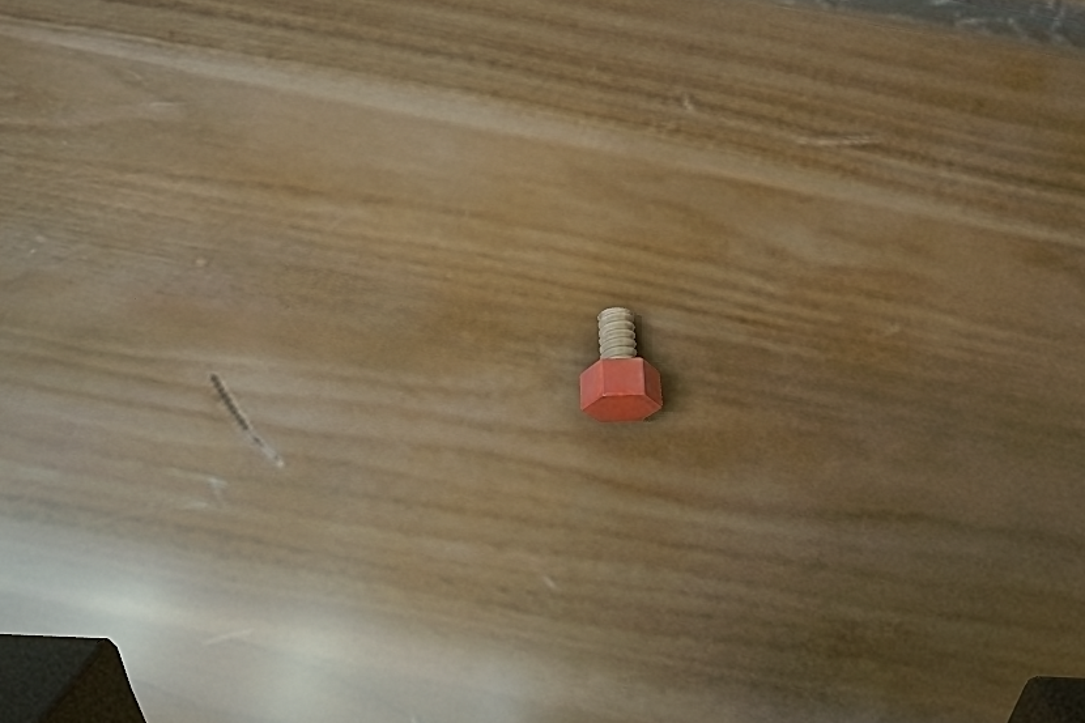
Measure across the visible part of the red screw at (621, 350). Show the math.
Actual size ≈ 3.6 cm
Edges: (621, 307), (621, 422)
Size in the image = 422 - 307 = 115 px
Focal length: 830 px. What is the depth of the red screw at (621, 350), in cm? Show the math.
Depth = focal length × actual size / size in the image = 830 × 3.6 / 115 = 26.0 cm
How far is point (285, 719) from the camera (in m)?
0.232
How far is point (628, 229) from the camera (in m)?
0.287
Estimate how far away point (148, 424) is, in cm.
25.7
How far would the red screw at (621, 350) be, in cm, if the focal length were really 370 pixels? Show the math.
Depth = focal length × actual size / size in the image = 370 × 3.6 / 115 = 11.6 cm
